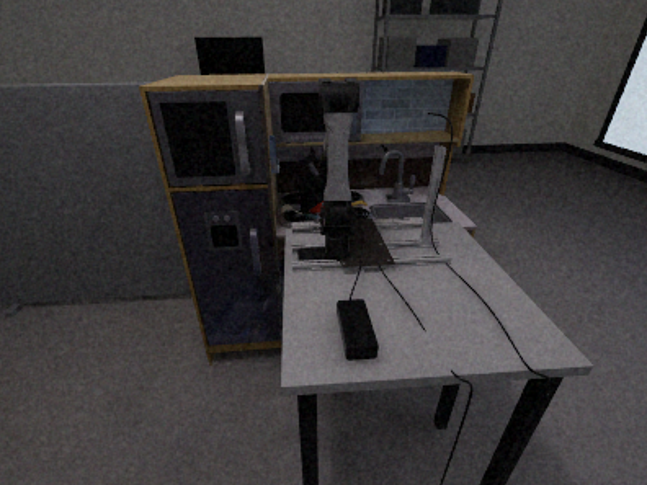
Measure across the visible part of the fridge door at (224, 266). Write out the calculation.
Physical span ≈ 28.5 cm
Edge pixels: (191, 270), (274, 262)
Span in pixels = √((274 − 191)² + (270 − 262)²) = 83 px
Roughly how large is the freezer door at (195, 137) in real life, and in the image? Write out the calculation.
Physical span ≈ 28.7 cm
Edge pixels: (158, 139), (262, 135)
Span in pixels = √((262 − 158)² + (139 − 135)²) = 104 px
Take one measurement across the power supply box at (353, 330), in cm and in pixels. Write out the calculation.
Physical span ≈ 6.1 cm
Edge pixels: (340, 333), (372, 326)
Span in pixels = √((372 − 340)² + (333 − 326)²) = 33 px
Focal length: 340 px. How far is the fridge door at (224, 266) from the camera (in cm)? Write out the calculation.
Depth = focal length × physical span ÷ span in pixels = 340 × 28.5 ÷ 83 = 116.7 cm
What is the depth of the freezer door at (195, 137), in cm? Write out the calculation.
Depth = focal length × physical span ÷ span in pixels = 340 × 28.7 ÷ 104 = 93.8 cm
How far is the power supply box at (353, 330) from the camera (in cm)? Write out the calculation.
Depth = focal length × physical span ÷ span in pixels = 340 × 6.1 ÷ 33 = 62.8 cm
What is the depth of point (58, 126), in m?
1.31
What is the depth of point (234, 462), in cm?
108.2
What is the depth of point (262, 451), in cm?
111.2
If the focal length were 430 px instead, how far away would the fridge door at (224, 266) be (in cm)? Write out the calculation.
Depth = focal length × physical span ÷ span in pixels = 430 × 28.5 ÷ 83 = 147.7 cm
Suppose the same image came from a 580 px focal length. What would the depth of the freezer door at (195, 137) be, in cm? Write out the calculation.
Depth = focal length × physical span ÷ span in pixels = 580 × 28.7 ÷ 104 = 160.1 cm
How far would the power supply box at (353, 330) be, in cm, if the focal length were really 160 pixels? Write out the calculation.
Depth = focal length × physical span ÷ span in pixels = 160 × 6.1 ÷ 33 = 29.6 cm
